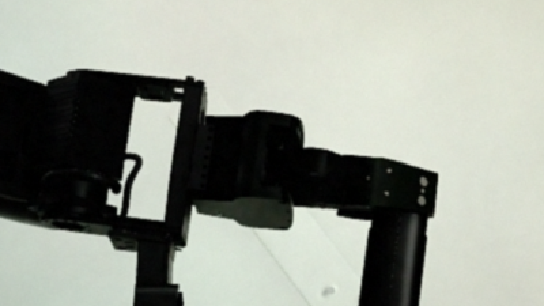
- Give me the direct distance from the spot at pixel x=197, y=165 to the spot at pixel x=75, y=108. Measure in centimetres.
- ~8.3 cm
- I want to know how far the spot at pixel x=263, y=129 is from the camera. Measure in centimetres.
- ~100.8 cm
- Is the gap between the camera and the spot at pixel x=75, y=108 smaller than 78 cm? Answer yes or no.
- No
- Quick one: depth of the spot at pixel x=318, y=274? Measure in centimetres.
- ~170.8 cm
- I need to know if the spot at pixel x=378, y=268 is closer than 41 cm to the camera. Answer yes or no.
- No
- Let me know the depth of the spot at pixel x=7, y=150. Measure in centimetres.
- ~104.8 cm
